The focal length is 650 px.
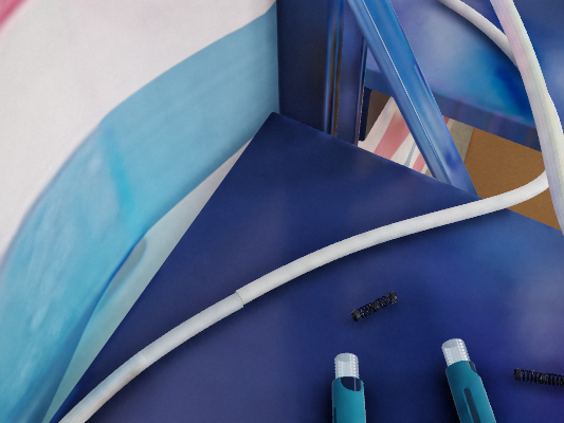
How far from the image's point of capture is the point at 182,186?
0.30 metres

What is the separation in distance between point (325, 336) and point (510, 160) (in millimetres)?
883

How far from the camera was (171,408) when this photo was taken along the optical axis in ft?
0.75

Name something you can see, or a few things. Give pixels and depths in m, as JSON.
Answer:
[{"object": "loose pen spring", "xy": [517, 373], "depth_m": 0.231}, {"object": "teal pen grip", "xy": [344, 398], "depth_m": 0.219}]

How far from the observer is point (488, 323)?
24.9cm

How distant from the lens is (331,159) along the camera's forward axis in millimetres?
307

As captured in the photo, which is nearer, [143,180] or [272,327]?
[272,327]

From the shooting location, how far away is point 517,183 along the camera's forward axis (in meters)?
1.07

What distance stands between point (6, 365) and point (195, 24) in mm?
141

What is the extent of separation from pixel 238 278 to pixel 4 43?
0.13 meters

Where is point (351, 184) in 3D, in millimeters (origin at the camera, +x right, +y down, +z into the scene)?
(32, -12, 297)

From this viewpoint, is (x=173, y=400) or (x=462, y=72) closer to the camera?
(x=173, y=400)

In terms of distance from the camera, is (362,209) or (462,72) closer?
(362,209)

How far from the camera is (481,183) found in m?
1.11

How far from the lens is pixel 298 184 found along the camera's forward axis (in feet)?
0.97

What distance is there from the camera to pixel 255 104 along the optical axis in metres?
0.32

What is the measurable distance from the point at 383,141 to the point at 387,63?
12.81 inches

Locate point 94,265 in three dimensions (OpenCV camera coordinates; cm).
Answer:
(-7.6, 2.2, 26.4)
